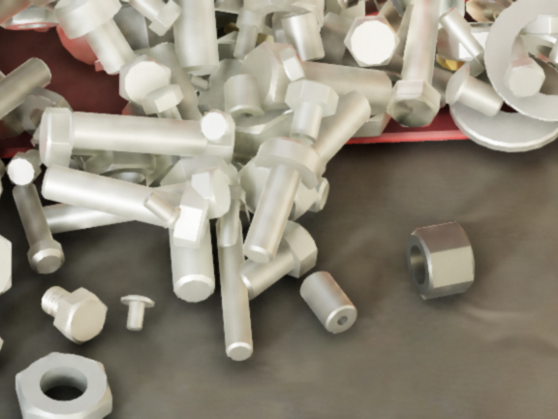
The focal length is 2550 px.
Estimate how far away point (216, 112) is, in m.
0.499
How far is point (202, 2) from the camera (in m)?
0.520
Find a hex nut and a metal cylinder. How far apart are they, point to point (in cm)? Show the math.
Hex nut: at (52, 370), depth: about 47.6 cm
Metal cylinder: at (322, 289), depth: about 49.2 cm
Gap in the image plane: about 5.3 cm
Depth gap = 49.2 - 47.6 = 1.6 cm
Distance = sqrt(gap in the image plane^2 + depth gap^2) = sqrt(5.3^2 + 1.6^2) = 5.5 cm
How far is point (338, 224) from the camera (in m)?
0.517
